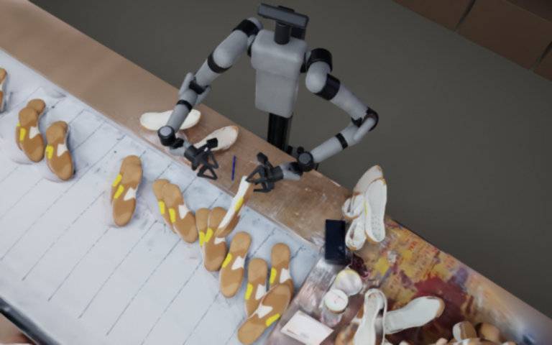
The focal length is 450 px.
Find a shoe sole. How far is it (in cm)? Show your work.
Pixel: (238, 205)
Endpoints: (221, 237), (249, 182)
Size in pixels = √((249 - 221)² + (237 - 182)²) = 62 px
Actual size ≈ 22.7 cm
Depth = focal length × actual size / size in pixels = 450 × 22.7 / 62 = 164.8 cm
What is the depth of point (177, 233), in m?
1.826
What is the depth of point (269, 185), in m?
1.735
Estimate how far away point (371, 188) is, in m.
1.868
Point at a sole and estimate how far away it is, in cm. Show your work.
Pixel: (181, 215)
Endpoints: (170, 183), (191, 243)
Size in pixels = √((191 - 170)² + (243 - 183)²) = 64 px
Actual size ≈ 26.9 cm
Depth = focal length × actual size / size in pixels = 450 × 26.9 / 64 = 189.1 cm
